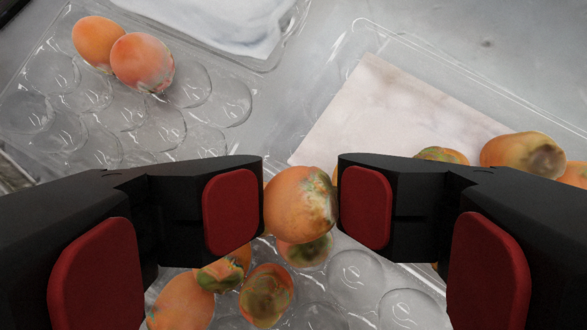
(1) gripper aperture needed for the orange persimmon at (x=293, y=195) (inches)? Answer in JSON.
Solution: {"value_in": 1.5}
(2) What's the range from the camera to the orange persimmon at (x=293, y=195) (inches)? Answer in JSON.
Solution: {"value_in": 4.9}
